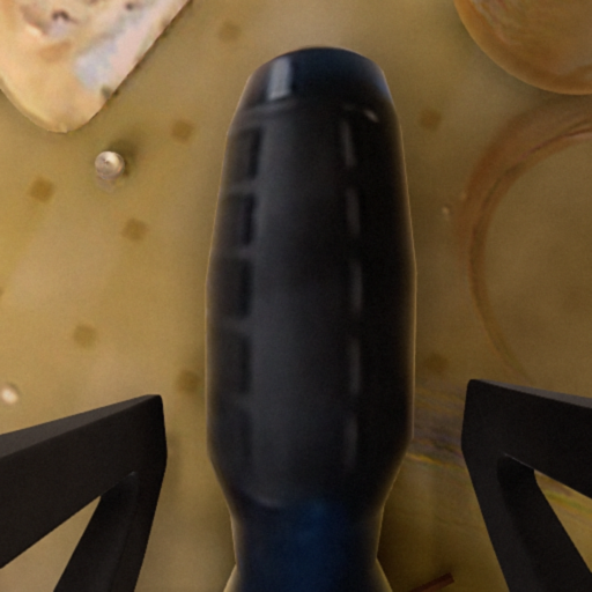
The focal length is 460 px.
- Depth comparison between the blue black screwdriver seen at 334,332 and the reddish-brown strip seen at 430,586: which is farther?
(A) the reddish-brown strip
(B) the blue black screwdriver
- A
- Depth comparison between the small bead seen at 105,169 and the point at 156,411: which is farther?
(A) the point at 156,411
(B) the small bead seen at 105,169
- B
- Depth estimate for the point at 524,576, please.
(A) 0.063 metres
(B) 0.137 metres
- A
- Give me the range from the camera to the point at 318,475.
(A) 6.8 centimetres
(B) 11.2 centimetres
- A
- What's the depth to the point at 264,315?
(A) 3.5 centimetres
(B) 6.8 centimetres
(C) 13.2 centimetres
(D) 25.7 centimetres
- B
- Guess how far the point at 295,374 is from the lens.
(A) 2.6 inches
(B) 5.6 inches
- A
